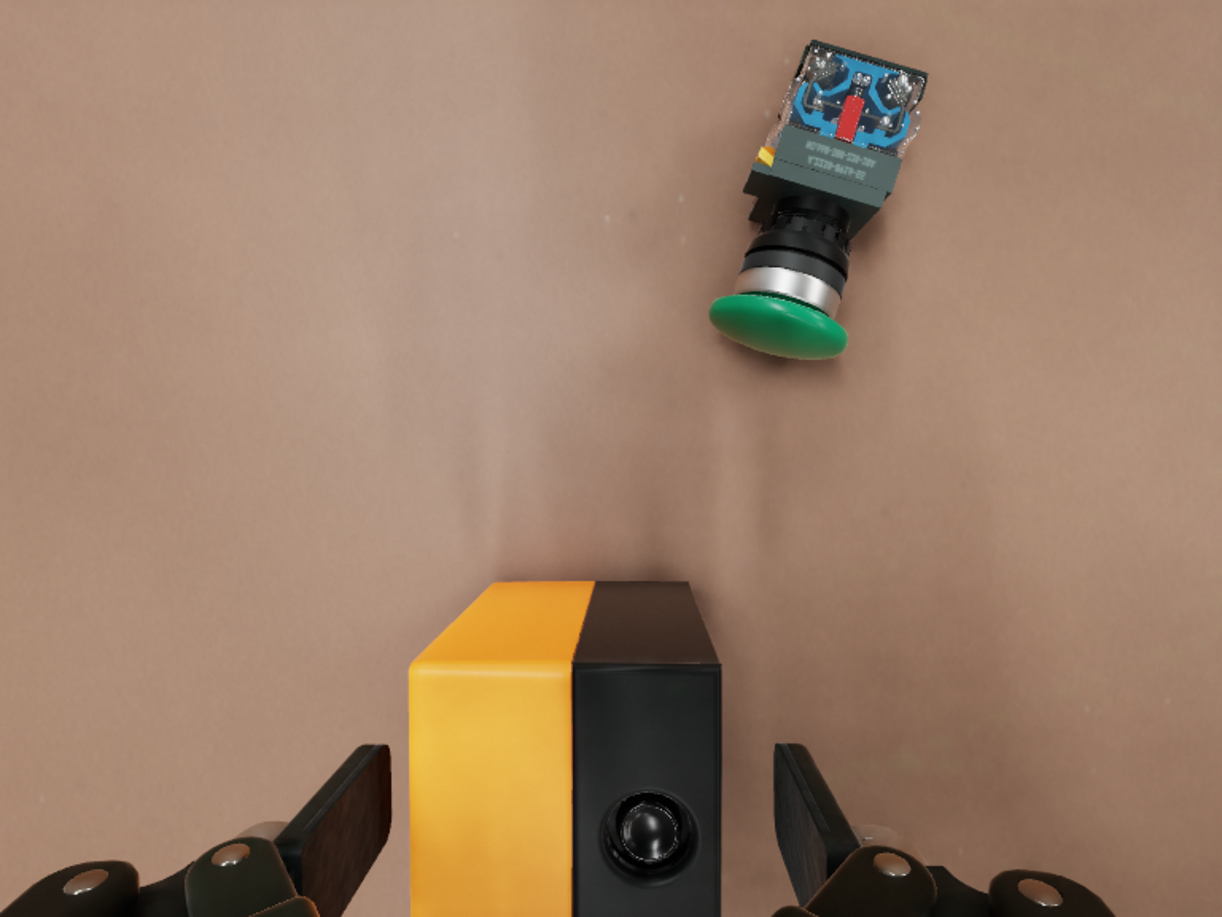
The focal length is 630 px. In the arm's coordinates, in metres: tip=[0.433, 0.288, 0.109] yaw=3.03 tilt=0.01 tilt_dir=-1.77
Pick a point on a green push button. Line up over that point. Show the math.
Green push button: at (815, 166)
Spot straight below the gripper: (596, 683)
Gap right in the picture ≈ 0.062 m
Gap up in the picture ≈ 0.149 m
Picture right, in the arm's axes = (cos(yaw), sin(yaw)) = (cos(3.03), sin(3.03)) = (-0.994, 0.111)
Picture up, in the arm's axes = (-sin(yaw), cos(yaw)) = (-0.111, -0.994)
Move = gap right × picture right + gap up × picture up = 0.062 × (-0.994, 0.111) + 0.149 × (-0.111, -0.994) = (-0.078, -0.141) m
Target = tip + move = (0.433, 0.288) + (-0.078, -0.141) = (0.355, 0.147) m
Distance to move = √((-0.078)² + (-0.141)²) = 0.161 m
Already lined up (within 0.02 m)? 0.161 ≥ 0.02, so no
